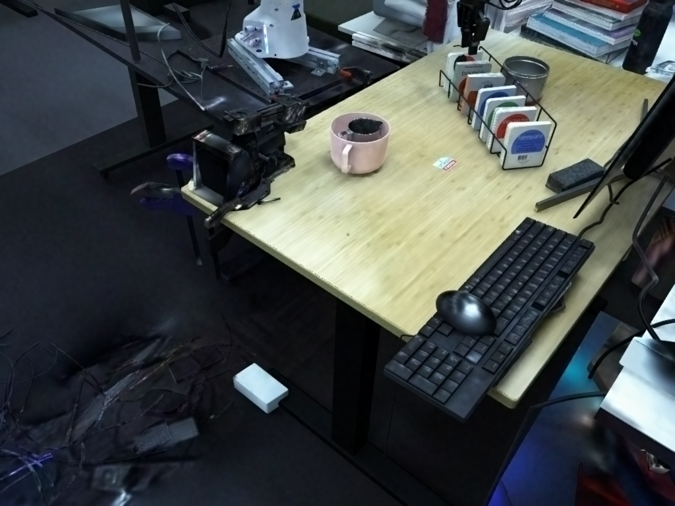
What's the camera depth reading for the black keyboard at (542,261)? Close to 0.93 meters.
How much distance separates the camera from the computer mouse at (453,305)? The camera is 0.82 meters from the computer mouse at (453,305).
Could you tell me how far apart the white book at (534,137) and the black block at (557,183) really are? They're about 0.11 meters apart.
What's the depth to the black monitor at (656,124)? Approximately 0.96 meters.
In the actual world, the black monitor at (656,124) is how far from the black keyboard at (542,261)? About 0.31 meters.
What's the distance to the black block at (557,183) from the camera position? Somewhere near 1.18 meters.
